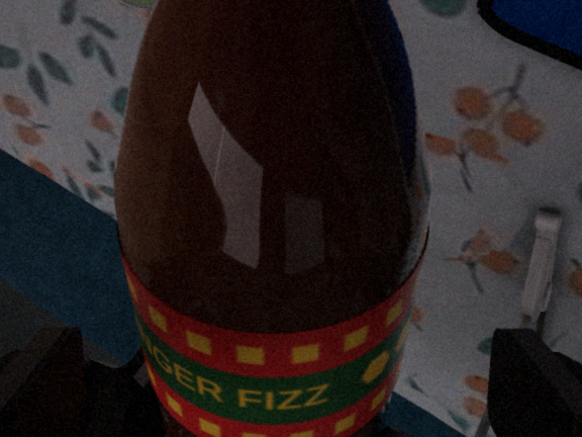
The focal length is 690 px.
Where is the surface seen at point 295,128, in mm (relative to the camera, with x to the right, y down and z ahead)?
(1, -13, 102)

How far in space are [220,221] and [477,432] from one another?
0.279 meters

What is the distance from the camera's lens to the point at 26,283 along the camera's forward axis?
0.829 meters

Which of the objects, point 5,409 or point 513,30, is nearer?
point 5,409

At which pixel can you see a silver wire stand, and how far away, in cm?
(545, 233), 38.7 cm

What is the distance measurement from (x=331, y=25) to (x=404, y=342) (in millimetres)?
80

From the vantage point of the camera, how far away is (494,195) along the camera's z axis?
40.1 centimetres

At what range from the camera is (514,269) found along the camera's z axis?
427 mm

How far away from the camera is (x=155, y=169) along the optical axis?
0.112 metres

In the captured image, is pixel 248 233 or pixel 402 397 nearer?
pixel 248 233

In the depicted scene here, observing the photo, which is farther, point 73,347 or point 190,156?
point 73,347

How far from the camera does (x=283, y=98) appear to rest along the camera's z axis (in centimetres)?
10.0

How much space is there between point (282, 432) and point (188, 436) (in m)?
0.028

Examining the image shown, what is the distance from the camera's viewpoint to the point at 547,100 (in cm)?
34.9

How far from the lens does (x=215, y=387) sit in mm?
136

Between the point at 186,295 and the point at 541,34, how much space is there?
26.5 cm

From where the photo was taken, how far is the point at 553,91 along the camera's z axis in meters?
0.345

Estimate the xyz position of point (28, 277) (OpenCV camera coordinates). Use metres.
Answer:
(-0.311, 0.070, 0.815)
